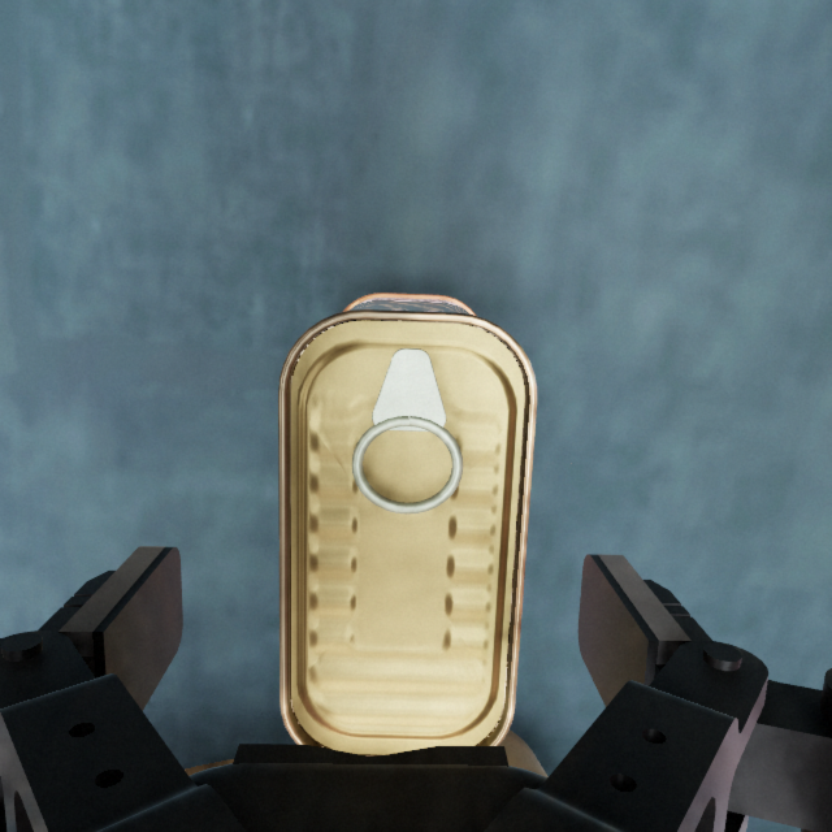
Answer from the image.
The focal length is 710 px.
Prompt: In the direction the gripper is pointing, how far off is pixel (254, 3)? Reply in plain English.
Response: Estimated 3.2 inches.

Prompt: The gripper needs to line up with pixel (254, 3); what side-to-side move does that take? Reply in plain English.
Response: 1.4 inches to the left, more or less.

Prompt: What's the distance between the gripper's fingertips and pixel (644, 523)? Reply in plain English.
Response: About 4.6 inches from pixel (644, 523).

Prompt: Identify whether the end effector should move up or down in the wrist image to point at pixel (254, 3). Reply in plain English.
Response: Up, in its own frame.

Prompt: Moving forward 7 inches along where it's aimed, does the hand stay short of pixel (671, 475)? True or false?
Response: false

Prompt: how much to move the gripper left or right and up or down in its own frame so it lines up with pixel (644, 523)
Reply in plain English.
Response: Shift 3.3 inches to the right and 0.6 inches down.

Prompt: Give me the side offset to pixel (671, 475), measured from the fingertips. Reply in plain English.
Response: Around 3.6 inches to the right.

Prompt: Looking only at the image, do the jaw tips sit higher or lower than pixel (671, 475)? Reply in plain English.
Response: The jaw tips are lower in the image.

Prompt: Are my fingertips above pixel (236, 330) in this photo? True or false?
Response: False.

